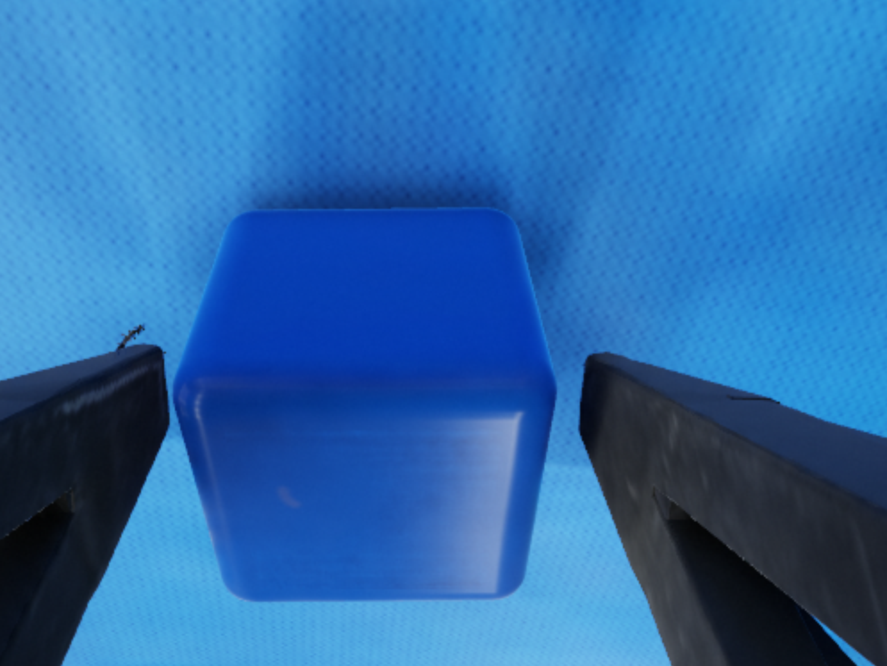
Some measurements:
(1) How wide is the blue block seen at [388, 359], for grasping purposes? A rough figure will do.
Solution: Roughly 4 centimetres
